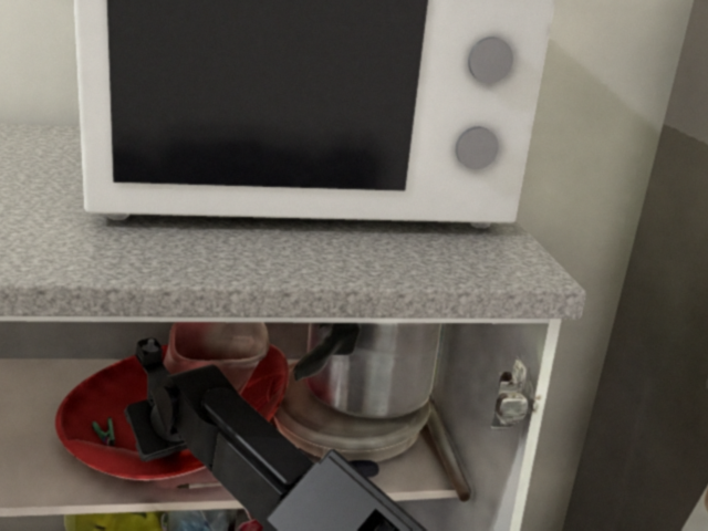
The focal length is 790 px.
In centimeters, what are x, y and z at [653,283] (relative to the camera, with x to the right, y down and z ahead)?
(45.6, 2.8, 122.7)

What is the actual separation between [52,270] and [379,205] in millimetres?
336

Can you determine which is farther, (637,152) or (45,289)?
(637,152)

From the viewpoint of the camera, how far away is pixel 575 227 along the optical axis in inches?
53.69

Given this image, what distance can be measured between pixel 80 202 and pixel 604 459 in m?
0.970

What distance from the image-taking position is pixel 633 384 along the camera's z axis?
4.196 feet

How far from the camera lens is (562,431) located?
154.3cm

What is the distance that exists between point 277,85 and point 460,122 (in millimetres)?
193

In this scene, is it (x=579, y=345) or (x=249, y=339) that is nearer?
(x=249, y=339)

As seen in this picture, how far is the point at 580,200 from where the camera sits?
134.4 centimetres

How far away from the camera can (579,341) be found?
146.2 cm

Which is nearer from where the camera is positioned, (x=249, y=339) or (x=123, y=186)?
(x=123, y=186)

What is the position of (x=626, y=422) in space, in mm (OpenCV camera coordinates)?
(440, 253, 1297)

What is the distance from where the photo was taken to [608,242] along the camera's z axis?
1.387 meters

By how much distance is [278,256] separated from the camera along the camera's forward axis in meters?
0.778

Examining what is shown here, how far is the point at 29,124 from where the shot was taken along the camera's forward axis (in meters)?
1.145

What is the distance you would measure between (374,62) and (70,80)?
55.9cm
